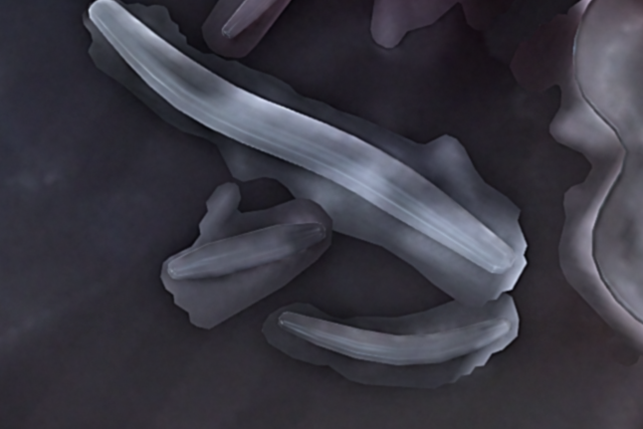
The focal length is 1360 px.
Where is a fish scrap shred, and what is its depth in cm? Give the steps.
Position in the image: (479, 256)
Endpoints: (83, 12), (524, 258)
Apparent size = √((524 − 83)² + (258 − 12)²) = 505 px
Real size ≈ 8.2 cm
Distance from the camera = focal length × real size / apparent size = 1360 × 8.2 / 505 = 22.1 cm
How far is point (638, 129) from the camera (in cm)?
22.3
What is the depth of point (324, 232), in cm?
20.8
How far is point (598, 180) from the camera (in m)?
0.219
